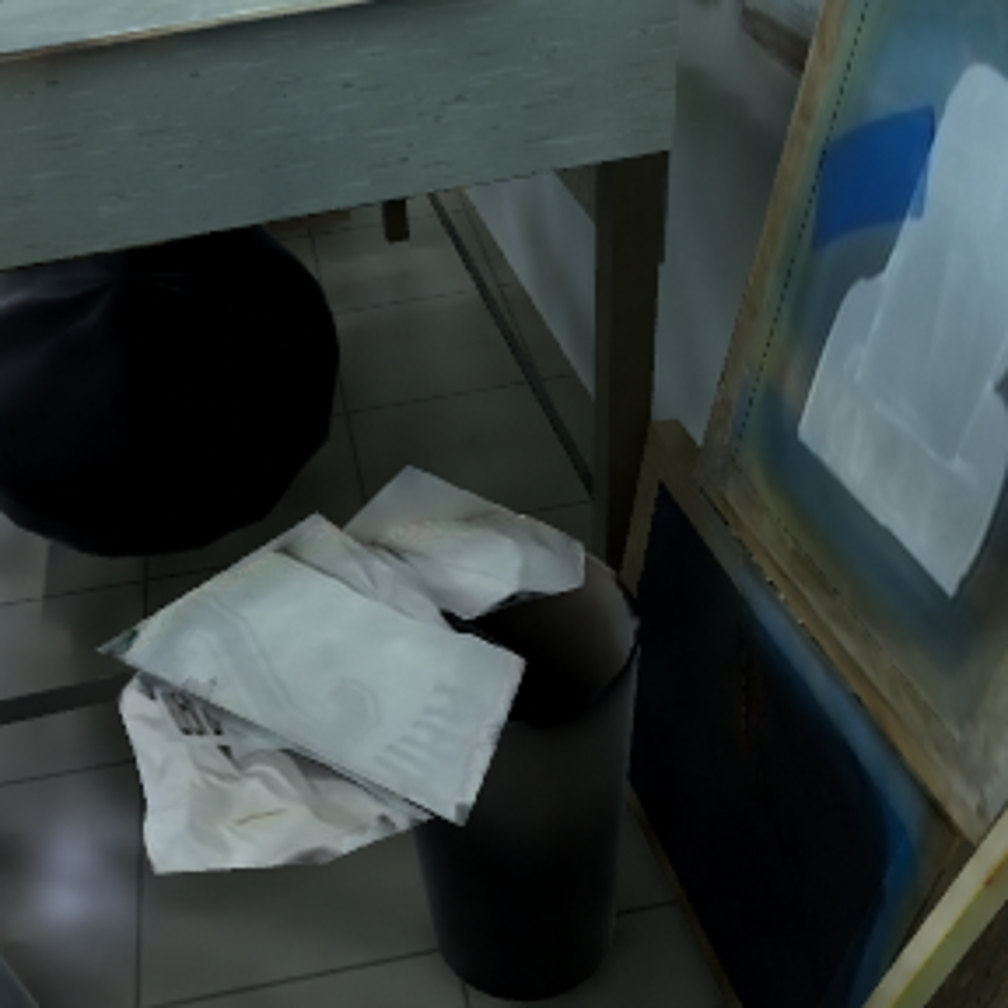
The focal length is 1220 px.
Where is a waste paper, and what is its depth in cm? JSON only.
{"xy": [397, 701], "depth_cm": 81.9}
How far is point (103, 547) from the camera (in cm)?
137.0
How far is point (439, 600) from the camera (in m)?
0.87
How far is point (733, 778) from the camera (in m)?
1.02
